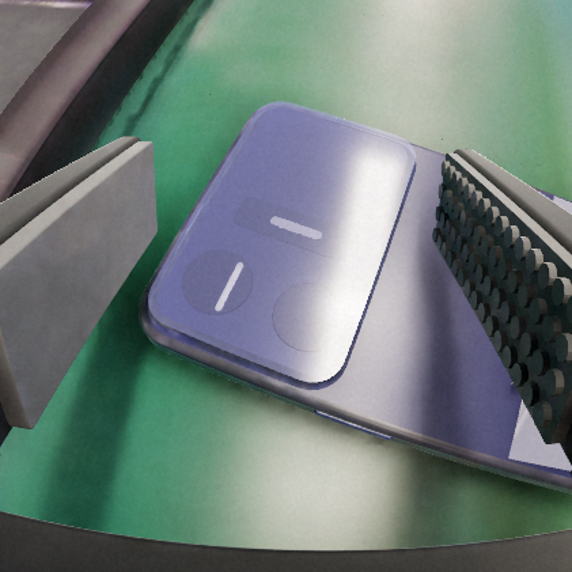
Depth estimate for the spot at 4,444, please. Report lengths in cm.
10.9 cm
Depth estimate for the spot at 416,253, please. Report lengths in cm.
12.2 cm
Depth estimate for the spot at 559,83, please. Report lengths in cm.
16.5 cm
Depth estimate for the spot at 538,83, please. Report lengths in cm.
16.4 cm
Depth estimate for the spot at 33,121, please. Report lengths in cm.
12.3 cm
